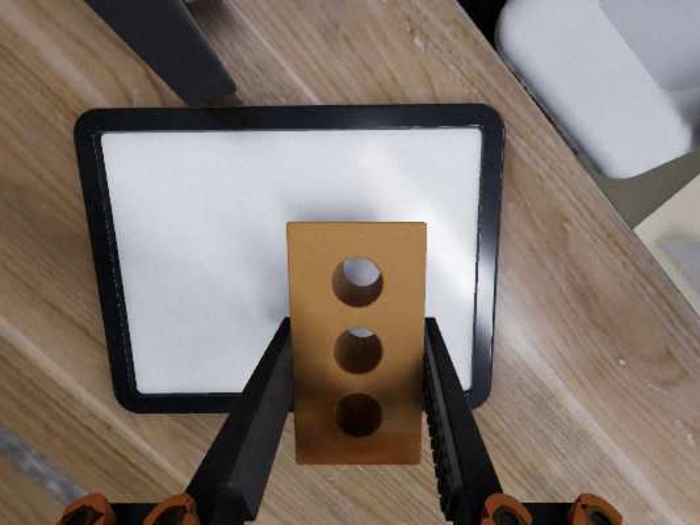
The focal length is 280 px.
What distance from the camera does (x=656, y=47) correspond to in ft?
0.896

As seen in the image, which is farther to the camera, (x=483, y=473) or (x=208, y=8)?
(x=208, y=8)

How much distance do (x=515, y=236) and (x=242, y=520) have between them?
20.5 cm

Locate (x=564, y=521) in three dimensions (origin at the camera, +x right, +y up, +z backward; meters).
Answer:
(0.047, -0.057, -0.056)

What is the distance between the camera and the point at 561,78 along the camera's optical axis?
1.139 ft

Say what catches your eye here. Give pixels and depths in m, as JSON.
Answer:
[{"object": "orange block", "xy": [347, 389], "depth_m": 0.111}]

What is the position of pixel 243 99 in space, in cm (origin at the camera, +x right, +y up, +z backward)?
(-6.9, 11.0, -19.6)

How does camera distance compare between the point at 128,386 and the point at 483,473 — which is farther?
the point at 128,386

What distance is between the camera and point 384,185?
0.187m

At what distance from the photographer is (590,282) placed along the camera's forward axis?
187 millimetres

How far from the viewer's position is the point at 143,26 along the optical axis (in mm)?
95

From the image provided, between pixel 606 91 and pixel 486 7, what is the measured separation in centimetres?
33.3

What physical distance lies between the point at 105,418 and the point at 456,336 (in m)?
0.283

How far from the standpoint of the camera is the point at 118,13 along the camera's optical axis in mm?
91

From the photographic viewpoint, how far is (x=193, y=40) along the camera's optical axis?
100 millimetres

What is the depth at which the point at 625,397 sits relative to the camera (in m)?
0.195

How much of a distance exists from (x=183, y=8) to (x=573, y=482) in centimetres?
37.2

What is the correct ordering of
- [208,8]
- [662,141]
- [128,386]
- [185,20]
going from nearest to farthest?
[185,20] → [208,8] → [128,386] → [662,141]
